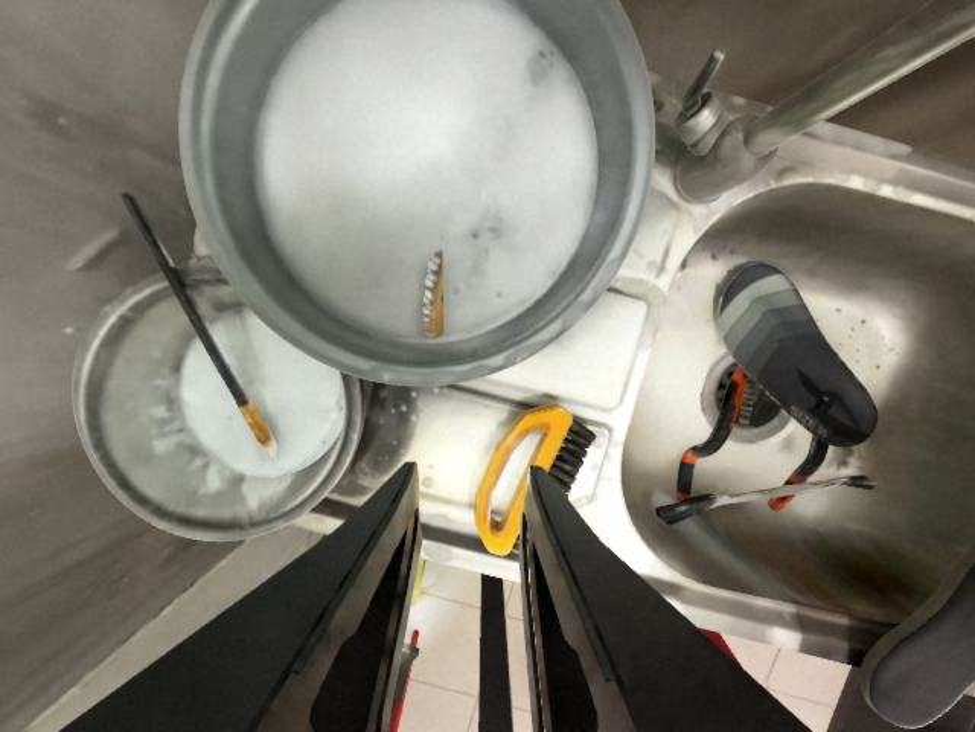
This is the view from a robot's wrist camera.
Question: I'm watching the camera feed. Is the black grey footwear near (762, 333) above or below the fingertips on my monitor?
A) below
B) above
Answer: B

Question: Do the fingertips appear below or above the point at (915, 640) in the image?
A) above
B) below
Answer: A

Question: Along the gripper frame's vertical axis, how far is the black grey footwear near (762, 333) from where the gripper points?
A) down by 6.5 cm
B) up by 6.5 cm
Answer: A

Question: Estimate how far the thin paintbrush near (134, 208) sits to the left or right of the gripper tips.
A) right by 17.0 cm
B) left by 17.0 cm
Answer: B

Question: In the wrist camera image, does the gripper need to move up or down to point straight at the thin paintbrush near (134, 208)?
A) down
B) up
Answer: B

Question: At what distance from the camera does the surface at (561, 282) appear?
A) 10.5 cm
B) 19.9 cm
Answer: B

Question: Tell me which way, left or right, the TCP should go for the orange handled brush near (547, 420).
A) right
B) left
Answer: A

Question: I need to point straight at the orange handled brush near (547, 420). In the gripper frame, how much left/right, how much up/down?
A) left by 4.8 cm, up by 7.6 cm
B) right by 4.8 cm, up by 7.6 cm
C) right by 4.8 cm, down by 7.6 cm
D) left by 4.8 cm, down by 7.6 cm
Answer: C

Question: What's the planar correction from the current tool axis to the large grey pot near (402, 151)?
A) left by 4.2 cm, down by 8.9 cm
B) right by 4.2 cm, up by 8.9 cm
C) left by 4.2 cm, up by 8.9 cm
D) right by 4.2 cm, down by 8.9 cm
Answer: C

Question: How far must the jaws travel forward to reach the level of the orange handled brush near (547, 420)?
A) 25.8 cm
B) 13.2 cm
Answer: B

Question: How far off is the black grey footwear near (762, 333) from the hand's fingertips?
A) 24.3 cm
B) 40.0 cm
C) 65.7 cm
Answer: B

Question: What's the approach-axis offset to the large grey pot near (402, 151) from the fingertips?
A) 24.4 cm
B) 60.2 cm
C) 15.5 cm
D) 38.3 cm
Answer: C

